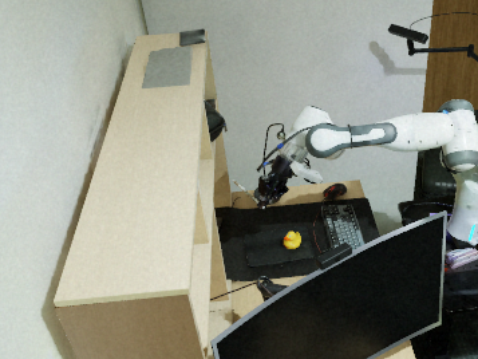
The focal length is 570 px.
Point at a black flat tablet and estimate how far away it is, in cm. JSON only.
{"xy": [275, 251], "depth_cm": 220.2}
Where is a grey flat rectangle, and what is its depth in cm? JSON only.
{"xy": [170, 66], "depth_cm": 182.9}
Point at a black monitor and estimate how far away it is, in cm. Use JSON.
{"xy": [356, 308], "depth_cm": 154.7}
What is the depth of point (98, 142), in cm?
160.5
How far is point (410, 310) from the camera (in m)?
1.676
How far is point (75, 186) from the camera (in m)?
1.378
